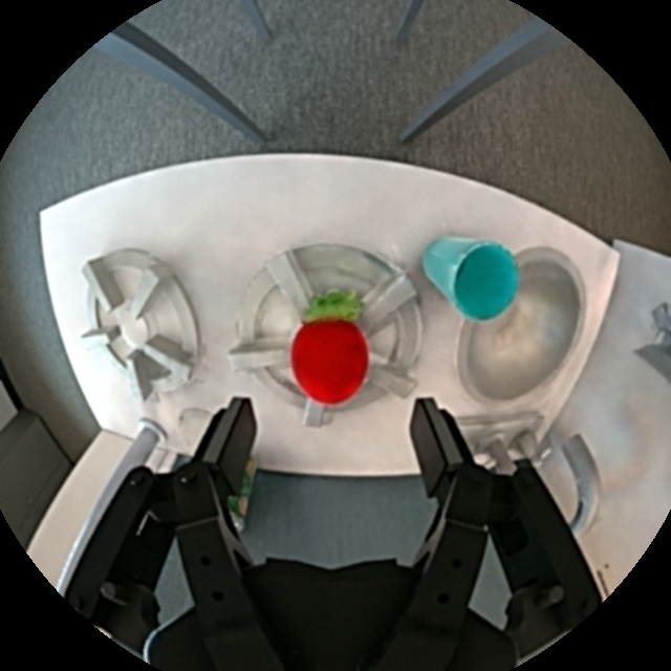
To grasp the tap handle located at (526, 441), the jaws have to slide right.
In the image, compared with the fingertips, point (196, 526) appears lower.
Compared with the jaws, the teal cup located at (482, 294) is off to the right.
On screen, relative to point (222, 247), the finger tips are lower.
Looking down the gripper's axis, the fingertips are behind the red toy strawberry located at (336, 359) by 3.2 cm.
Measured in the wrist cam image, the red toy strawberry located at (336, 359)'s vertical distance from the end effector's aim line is 0.8 cm up.
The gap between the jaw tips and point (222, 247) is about 12.7 cm.
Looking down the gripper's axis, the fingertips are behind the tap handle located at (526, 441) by 6.3 cm.
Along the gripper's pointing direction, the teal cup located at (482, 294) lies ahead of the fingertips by 4.9 cm.
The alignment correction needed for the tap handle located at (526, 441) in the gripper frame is 21.4 cm right and 12.4 cm down.
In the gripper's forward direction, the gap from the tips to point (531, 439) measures 6.2 cm.
